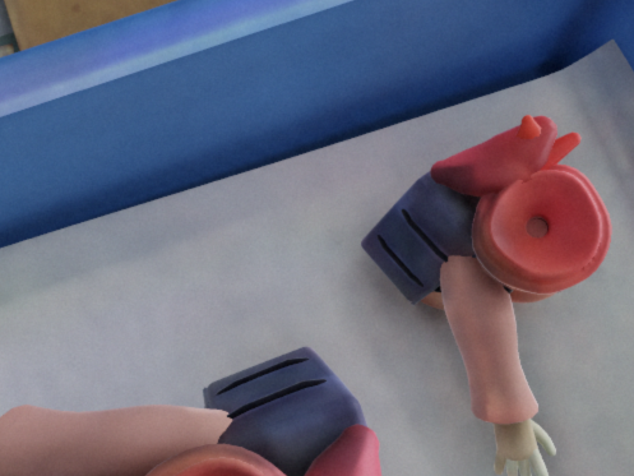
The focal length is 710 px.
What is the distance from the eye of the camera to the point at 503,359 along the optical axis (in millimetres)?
209

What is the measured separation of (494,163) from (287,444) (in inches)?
4.12

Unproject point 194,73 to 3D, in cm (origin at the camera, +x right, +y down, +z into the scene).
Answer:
(-3.9, -5.2, 22.4)

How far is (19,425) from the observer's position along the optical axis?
0.140 m

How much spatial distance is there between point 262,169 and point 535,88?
11.3cm

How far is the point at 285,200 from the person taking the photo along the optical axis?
26.8 cm

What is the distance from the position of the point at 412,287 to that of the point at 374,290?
3.5 cm

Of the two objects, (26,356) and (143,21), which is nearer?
(143,21)

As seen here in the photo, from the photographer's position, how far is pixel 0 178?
23.1 centimetres

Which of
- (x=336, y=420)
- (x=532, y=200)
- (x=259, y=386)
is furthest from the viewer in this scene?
(x=532, y=200)

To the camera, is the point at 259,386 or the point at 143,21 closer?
the point at 259,386

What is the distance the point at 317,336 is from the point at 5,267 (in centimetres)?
11.6

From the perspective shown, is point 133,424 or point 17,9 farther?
point 17,9

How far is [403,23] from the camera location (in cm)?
24.5

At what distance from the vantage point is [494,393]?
8.35 inches

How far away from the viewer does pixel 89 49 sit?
0.688 ft

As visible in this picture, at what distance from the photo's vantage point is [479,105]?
28.4 cm

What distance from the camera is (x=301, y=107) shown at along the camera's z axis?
0.873 feet

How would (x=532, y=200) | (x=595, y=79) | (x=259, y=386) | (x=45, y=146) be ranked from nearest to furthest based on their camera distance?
(x=259, y=386)
(x=532, y=200)
(x=45, y=146)
(x=595, y=79)

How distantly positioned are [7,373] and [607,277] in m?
0.219

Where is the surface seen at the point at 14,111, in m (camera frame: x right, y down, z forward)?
(-0.090, -0.038, 0.206)

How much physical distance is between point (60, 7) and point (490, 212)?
210mm

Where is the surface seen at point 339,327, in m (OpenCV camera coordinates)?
(0.008, 0.032, 0.258)
